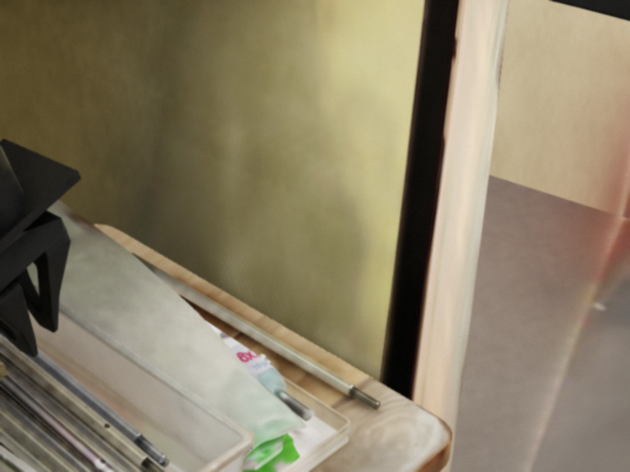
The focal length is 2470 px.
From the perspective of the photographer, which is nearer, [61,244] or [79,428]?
[61,244]

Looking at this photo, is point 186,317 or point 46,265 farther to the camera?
point 186,317

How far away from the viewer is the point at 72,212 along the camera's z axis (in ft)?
5.291

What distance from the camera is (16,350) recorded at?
1478mm

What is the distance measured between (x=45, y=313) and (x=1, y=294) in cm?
6.8

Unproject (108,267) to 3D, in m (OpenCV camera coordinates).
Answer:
(-0.130, 0.020, 1.561)

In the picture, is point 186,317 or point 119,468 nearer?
point 119,468

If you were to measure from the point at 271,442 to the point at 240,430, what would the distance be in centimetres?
6.5

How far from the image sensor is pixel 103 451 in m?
1.438

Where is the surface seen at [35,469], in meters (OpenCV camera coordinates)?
(-0.160, 0.134, 1.417)

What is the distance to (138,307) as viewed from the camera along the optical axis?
1530 mm

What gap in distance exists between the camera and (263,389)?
148.8 centimetres

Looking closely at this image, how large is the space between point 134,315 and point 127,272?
0.044m

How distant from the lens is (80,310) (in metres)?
1.524

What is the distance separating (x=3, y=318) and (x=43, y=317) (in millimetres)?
64

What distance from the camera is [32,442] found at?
1428 mm

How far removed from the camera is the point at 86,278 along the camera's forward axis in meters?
1.550
